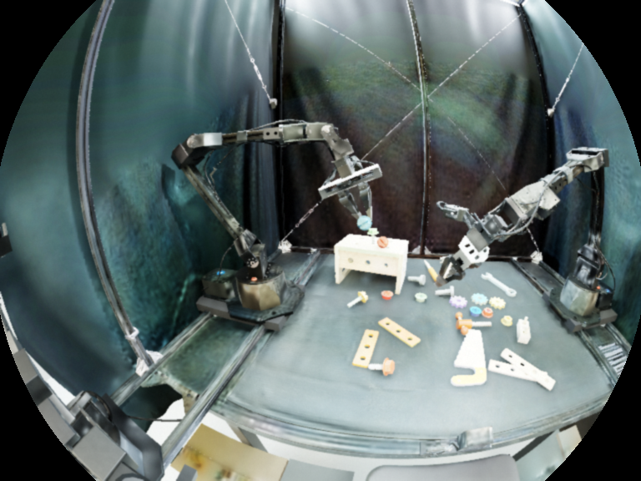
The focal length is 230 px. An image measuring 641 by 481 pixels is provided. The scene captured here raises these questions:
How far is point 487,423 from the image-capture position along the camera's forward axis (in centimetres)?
20.5

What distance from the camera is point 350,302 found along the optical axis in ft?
1.92

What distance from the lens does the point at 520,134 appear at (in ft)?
1.95

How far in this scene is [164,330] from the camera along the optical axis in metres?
0.40

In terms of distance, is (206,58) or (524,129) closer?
(206,58)

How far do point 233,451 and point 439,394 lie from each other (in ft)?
2.47

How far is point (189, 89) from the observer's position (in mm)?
414

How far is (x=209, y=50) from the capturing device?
0.43 m

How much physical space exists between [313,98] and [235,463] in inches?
55.28

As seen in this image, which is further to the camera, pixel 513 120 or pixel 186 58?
pixel 513 120

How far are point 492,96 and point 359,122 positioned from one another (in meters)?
0.58

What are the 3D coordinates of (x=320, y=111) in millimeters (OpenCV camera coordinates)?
(2, -509, 797)

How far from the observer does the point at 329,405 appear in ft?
1.00

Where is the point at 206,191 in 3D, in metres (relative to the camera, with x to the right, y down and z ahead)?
(-0.261, -0.112, 0.466)

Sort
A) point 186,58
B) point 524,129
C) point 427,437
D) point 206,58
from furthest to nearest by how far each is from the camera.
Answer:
point 524,129 → point 206,58 → point 186,58 → point 427,437

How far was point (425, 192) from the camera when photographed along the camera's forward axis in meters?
0.77

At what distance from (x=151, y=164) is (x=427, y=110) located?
86.5 cm
